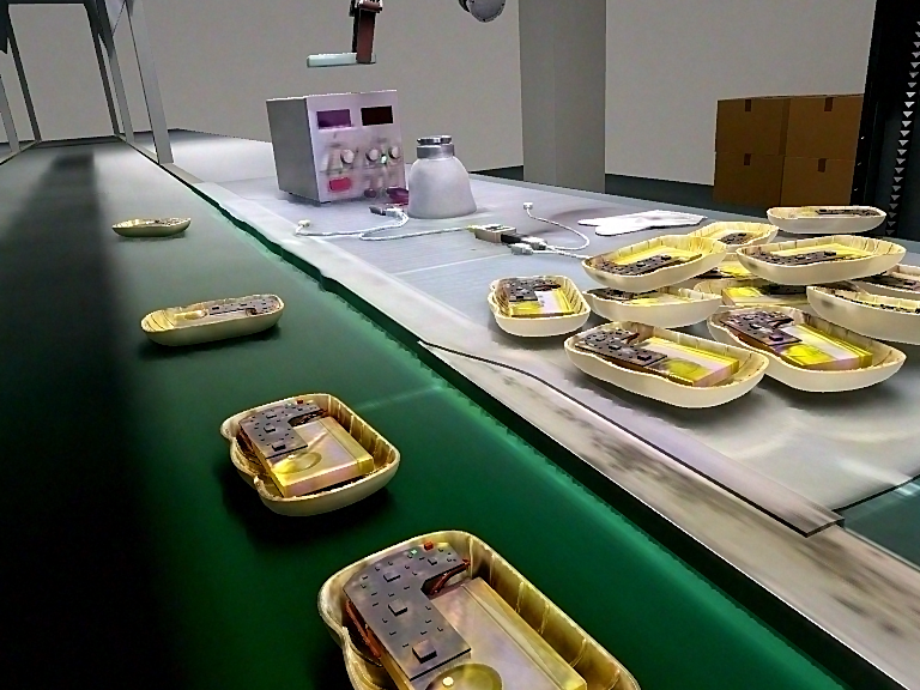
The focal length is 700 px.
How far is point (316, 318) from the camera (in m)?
0.541
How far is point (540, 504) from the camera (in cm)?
28.1
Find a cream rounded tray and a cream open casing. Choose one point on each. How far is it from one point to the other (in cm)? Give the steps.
Cream rounded tray: pixel (803, 265), depth ~ 41.8 cm
Cream open casing: pixel (312, 457), depth ~ 29.7 cm
Offset in the image plane ~ 28.5 cm
Depth offset = 41.8 - 29.7 = 12.1 cm
Distance = sqrt(offset in the image plane**2 + depth offset**2) = sqrt(28.5**2 + 12.1**2) = 31.0 cm
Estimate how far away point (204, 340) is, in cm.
48.9
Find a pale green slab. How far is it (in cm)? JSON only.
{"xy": [332, 60], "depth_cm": 97.1}
